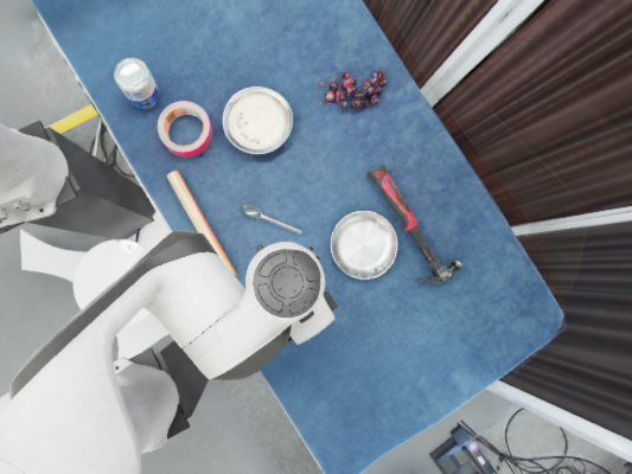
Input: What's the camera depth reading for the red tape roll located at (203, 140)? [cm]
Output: about 86.1 cm
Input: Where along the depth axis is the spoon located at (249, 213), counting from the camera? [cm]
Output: about 90.5 cm
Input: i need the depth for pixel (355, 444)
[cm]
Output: about 90.0 cm
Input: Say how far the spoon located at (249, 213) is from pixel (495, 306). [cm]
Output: about 54.0 cm
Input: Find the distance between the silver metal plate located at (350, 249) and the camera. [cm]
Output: about 92.4 cm
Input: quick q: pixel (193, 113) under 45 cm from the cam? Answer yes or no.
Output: no
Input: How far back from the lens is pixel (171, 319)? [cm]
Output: about 46.6 cm
